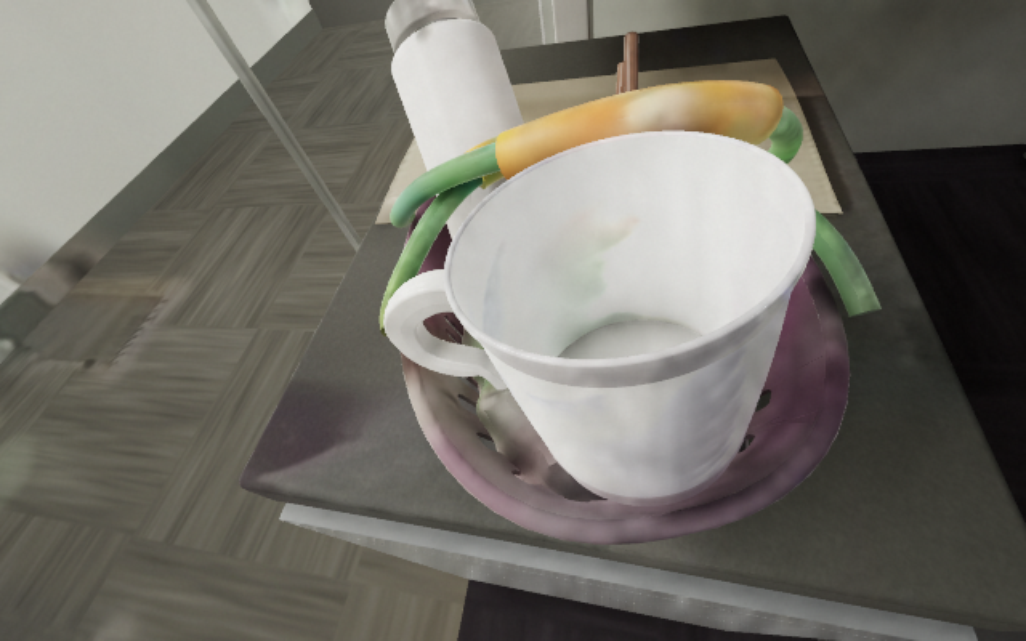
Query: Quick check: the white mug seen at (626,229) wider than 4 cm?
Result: Yes
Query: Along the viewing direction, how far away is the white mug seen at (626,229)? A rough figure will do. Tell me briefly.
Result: Looking through the camera, the white mug seen at (626,229) is about 13 cm away.
